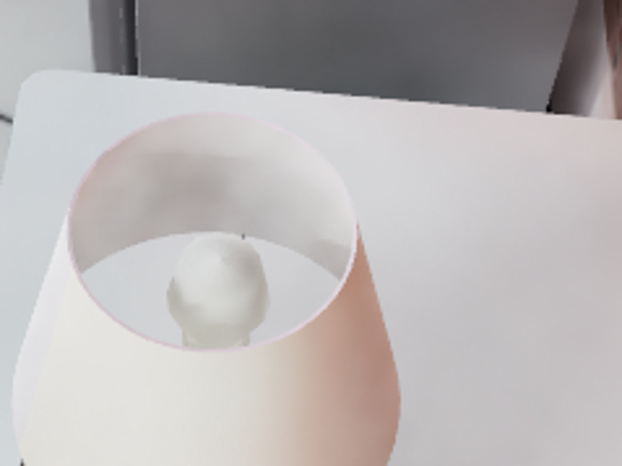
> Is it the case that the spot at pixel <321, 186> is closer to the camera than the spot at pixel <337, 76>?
yes
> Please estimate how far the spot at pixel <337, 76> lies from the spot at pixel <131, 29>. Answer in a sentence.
It's about 25cm.
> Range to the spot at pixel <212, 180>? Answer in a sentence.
That's 92cm.
